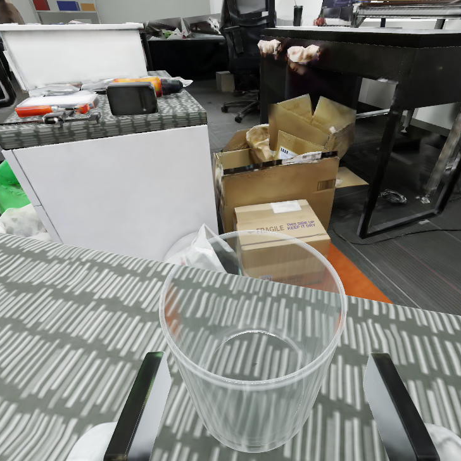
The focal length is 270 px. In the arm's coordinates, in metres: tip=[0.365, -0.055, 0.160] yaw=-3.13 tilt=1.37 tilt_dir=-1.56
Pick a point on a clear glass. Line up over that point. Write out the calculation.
Clear glass: pixel (241, 315)
Where the gripper would land: (263, 396)
Gap right in the picture ≈ -0.014 m
Gap up in the picture ≈ 0.046 m
Picture right, in the arm's axes = (cos(yaw), sin(yaw)) = (cos(-3.13), sin(-3.13)) = (-1.000, -0.012)
Picture up, in the arm's axes = (-sin(yaw), cos(yaw)) = (0.012, -1.000)
Move = gap right · picture right + gap up · picture up = -0.014 · (-1.000, -0.012) + 0.046 · (0.012, -1.000) = (0.015, -0.046) m
Goal = tip + move = (0.365, -0.055) + (0.015, -0.046) = (0.380, -0.101) m
Length of the move = √(0.015² + (-0.046)²) = 0.048 m
Already lined up (within 0.02 m)? 0.048 ≥ 0.02, so no
